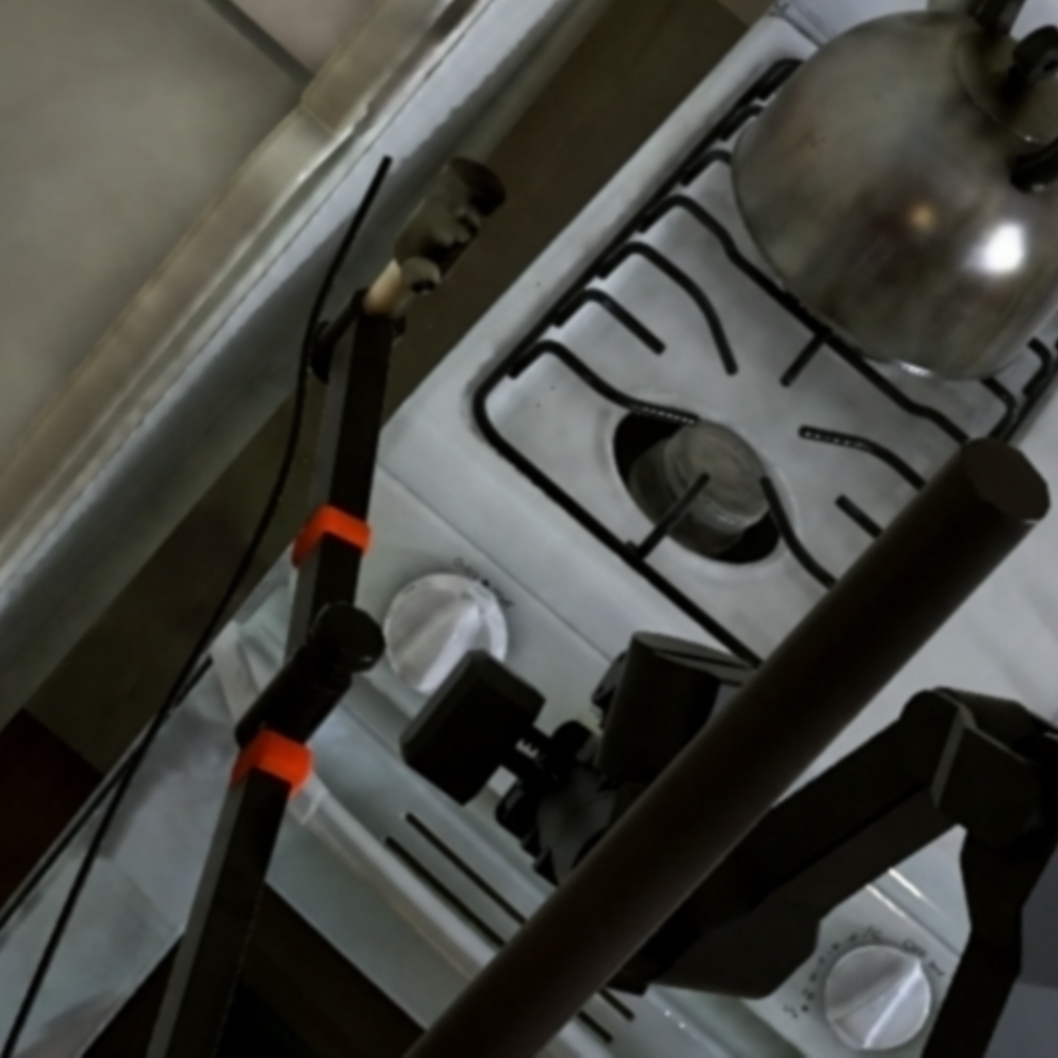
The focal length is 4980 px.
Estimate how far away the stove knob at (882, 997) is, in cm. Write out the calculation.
Physical size: about 5.1 cm
Edge pixels: (824, 997), (930, 997)
Size in the image = 930 - 824 = 106 px
Depth = focal length * physical size / size in the image = 4980 * 5.1 / 106 = 239.6 cm
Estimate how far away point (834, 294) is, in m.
2.58
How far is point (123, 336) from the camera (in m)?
2.17
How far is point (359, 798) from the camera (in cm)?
248.0
